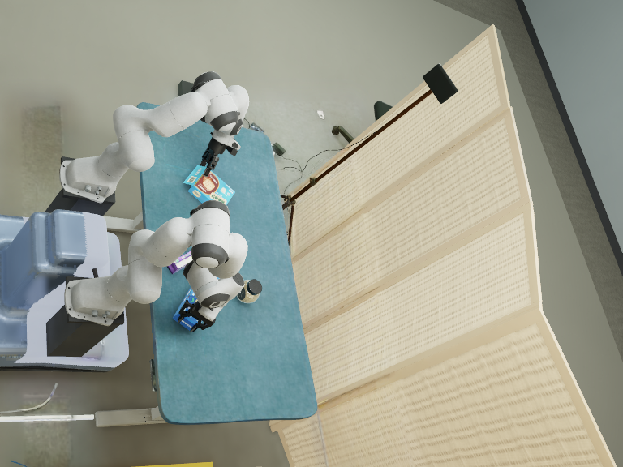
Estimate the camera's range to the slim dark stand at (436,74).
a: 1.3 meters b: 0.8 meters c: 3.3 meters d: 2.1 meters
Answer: c
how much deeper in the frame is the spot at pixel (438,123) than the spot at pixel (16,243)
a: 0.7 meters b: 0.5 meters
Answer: a
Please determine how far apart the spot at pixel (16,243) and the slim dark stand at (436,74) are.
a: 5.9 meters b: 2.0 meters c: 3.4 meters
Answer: b
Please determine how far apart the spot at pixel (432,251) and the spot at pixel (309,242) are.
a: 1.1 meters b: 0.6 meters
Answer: a
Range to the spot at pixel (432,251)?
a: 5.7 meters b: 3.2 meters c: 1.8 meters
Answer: b
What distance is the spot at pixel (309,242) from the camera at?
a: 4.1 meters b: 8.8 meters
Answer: a
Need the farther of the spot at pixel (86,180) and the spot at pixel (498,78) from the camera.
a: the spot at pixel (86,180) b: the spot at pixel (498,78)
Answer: b
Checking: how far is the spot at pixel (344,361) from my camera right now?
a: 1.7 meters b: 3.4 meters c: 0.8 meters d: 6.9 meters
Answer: b
